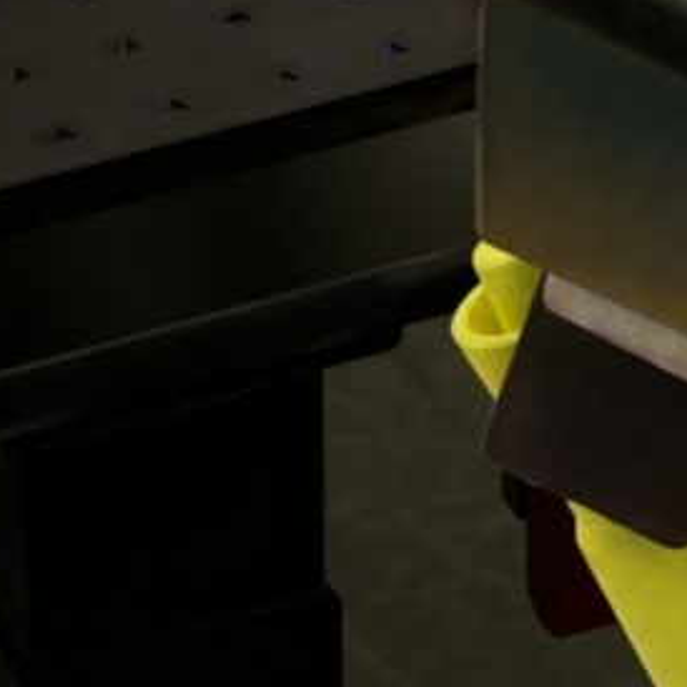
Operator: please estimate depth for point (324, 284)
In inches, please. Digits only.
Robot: 31.7
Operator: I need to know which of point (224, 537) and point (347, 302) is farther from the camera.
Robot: point (224, 537)
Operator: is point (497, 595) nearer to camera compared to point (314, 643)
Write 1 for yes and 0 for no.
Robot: 0
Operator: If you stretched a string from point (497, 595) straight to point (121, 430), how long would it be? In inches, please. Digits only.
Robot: 39.7
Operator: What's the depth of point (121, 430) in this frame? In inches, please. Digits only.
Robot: 35.7
